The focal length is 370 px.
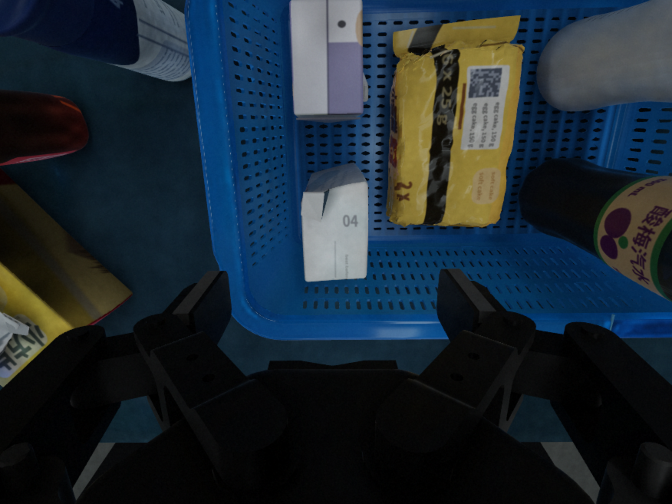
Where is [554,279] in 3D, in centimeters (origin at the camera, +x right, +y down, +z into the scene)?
(17.1, 2.1, 29.3)

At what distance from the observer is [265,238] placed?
27.3 centimetres

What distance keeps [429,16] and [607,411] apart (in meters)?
0.291

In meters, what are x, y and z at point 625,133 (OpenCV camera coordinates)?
(0.237, -0.098, 0.303)

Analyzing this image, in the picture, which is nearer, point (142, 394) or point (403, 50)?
point (142, 394)

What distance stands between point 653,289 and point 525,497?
0.638ft

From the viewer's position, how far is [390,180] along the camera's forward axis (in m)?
0.300

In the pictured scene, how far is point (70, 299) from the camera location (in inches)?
11.84

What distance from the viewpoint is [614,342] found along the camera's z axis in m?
0.095

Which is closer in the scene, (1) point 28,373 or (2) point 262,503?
(2) point 262,503

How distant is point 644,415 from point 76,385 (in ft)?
0.395

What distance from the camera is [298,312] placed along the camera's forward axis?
0.262m

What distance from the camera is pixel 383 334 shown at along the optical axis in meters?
0.257

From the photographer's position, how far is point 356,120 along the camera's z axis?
0.303m

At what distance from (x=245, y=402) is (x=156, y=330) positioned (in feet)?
0.163

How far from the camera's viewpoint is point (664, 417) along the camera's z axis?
0.071 meters

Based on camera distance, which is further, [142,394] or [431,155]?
[431,155]
